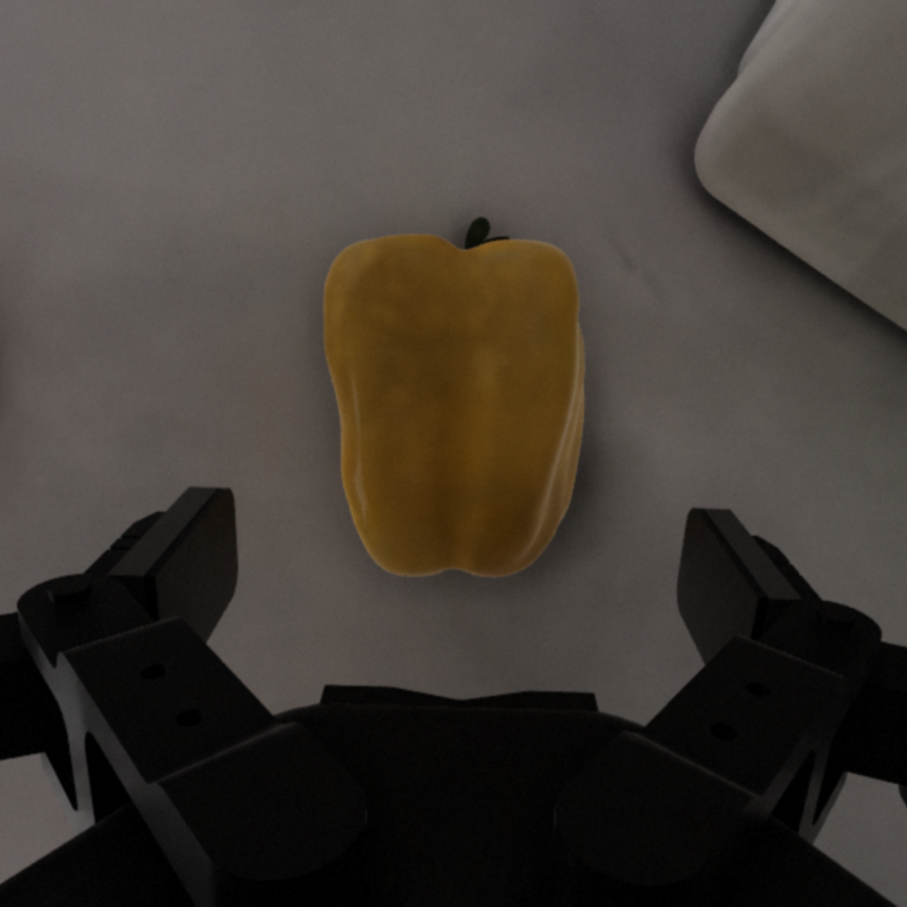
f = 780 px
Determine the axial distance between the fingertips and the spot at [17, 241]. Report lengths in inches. 4 inches
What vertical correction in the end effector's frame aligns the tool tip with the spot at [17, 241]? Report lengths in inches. 2 inches up
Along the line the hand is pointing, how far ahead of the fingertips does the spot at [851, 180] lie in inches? 2 inches
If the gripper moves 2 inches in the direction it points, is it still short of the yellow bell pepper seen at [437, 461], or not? nope
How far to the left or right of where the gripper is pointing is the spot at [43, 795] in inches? 5 inches to the left
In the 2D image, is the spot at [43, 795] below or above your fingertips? below
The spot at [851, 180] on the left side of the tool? nope
